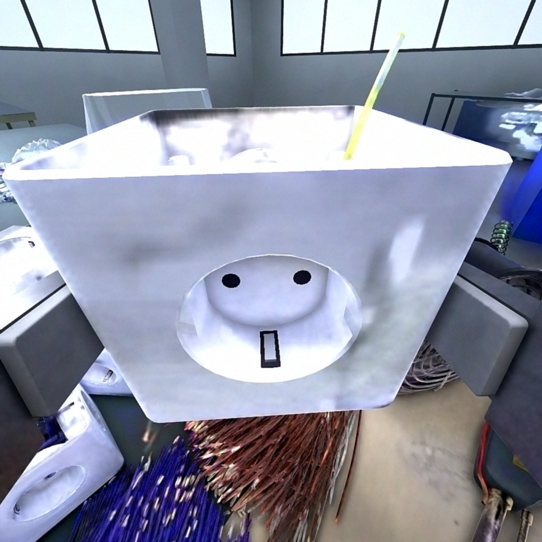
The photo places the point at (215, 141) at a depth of 0.102 m.
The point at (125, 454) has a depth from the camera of 0.233 m.
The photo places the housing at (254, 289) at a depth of 0.074 m.
